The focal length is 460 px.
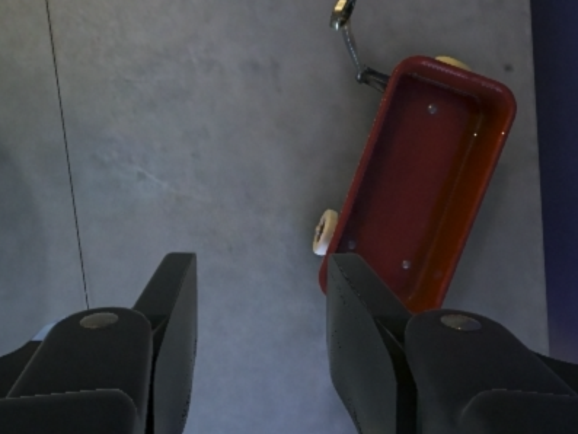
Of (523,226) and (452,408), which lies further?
(523,226)

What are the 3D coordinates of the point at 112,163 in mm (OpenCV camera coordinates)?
(-84, -25, 211)

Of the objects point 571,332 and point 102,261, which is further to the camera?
point 571,332

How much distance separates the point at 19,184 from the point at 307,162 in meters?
0.14

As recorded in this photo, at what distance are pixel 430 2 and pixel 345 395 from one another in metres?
0.19

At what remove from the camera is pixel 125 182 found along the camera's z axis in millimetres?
213

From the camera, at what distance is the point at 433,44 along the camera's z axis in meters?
0.22

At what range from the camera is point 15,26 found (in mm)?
196

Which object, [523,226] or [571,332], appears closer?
[523,226]

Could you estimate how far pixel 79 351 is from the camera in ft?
0.15

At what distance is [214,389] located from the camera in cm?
23.5

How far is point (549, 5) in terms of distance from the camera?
0.800 feet

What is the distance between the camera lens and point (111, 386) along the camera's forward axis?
0.130 ft

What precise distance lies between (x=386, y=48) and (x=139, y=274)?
15.9cm

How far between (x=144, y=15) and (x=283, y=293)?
0.482 feet

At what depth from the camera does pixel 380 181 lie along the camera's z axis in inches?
7.79

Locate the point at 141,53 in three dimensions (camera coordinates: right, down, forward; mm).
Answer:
(-69, -76, 204)

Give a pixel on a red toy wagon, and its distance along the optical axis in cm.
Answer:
(420, 169), 19.9 cm
